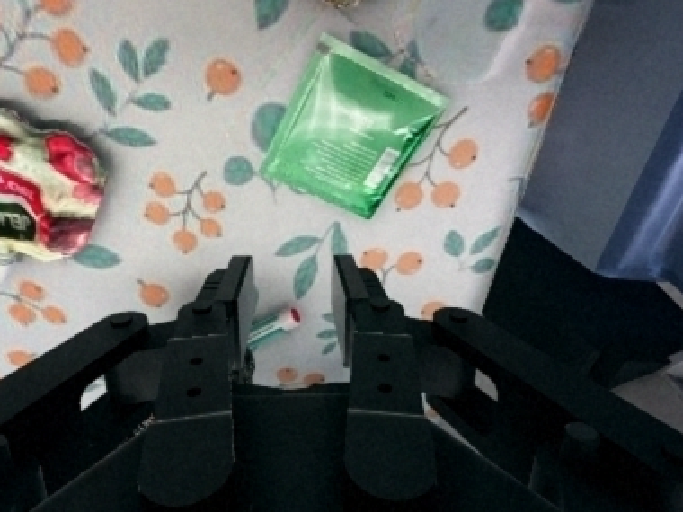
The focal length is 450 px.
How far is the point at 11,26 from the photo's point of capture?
0.767 ft

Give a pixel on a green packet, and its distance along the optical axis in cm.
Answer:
(363, 153), 29.4 cm

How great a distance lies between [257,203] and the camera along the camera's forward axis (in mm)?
321

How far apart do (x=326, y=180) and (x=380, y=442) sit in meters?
0.26

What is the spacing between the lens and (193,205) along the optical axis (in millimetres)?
316

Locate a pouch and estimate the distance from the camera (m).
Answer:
(62, 180), 0.261 m

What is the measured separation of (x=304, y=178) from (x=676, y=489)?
26.4cm

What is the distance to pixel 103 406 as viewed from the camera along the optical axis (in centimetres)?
10.6

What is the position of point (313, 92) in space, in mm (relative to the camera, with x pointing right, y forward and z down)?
(-18, 272, -101)

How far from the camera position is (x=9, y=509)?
0.07 metres

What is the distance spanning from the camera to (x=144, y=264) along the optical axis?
0.34m

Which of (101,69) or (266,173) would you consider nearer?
(101,69)

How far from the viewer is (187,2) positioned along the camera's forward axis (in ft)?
0.78

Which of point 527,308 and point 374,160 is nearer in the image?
point 374,160

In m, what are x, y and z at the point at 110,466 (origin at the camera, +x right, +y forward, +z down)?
(-0.035, 0.068, 0.032)

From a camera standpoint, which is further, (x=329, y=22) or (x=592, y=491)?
(x=329, y=22)

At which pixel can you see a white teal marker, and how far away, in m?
(257,335), 0.383 m

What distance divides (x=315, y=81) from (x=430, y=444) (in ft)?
0.81

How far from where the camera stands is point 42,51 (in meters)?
0.24

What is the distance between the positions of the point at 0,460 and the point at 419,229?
30.6cm
